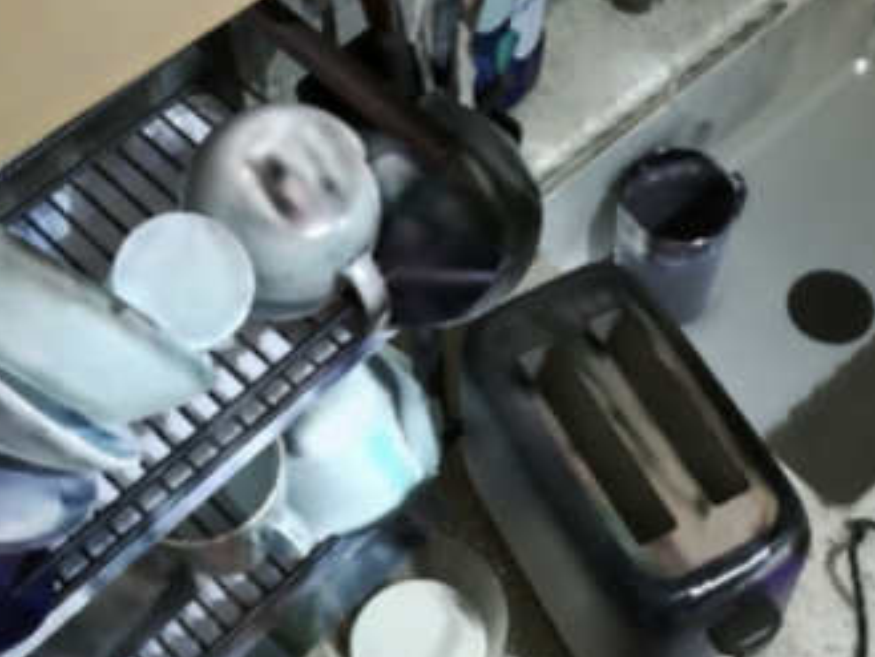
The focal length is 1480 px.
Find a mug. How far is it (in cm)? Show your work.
Position in the image: (695, 219)
Opposite edges: (617, 213), (725, 251)
Span in the image = √((725 - 617)² + (251 - 213)²) = 114 px
True span ≈ 10.4 cm
Depth = focal length · true span / span in the image = 1480 · 10.4 / 114 = 135.0 cm
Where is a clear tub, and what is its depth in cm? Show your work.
Position in the image: (426, 645)
Opposite edges: (313, 623), (515, 623)
Span in the image = 515 - 313 = 202 px
True span ≈ 13.3 cm
Depth = focal length · true span / span in the image = 1480 · 13.3 / 202 = 97.4 cm
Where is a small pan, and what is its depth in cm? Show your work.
Position in the image: (488, 206)
Opposite edges: (380, 223), (539, 190)
Span in the image = √((539 - 380)² + (223 - 190)²) = 162 px
True span ≈ 9.3 cm
Depth = focal length · true span / span in the image = 1480 · 9.3 / 162 = 85.0 cm
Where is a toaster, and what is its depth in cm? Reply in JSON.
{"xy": [610, 466], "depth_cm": 95.6}
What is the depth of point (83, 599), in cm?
75.8
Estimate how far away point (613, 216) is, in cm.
140.9
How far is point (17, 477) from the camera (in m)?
0.738
